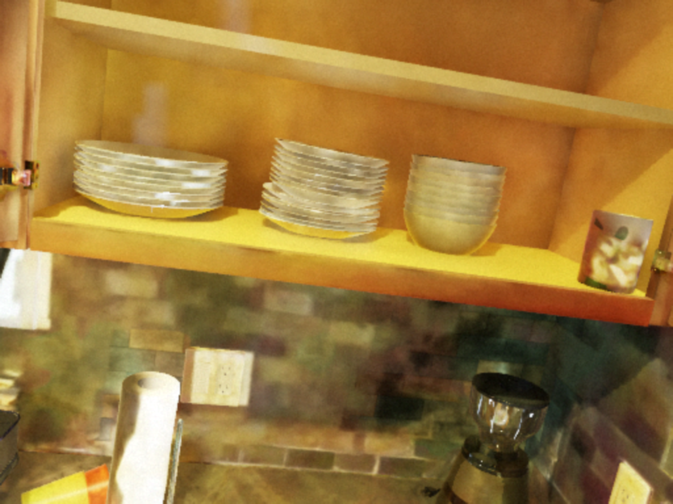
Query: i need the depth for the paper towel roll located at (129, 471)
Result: The camera is 87.6 centimeters from the paper towel roll located at (129, 471).
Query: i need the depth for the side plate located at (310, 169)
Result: The camera is 85.2 centimeters from the side plate located at (310, 169).
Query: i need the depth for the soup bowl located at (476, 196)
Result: The camera is 88.2 centimeters from the soup bowl located at (476, 196).
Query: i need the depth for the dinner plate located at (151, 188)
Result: The camera is 80.6 centimeters from the dinner plate located at (151, 188).
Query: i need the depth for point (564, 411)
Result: The camera is 113.0 centimeters from point (564, 411).
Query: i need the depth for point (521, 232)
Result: The camera is 115.0 centimeters from point (521, 232).
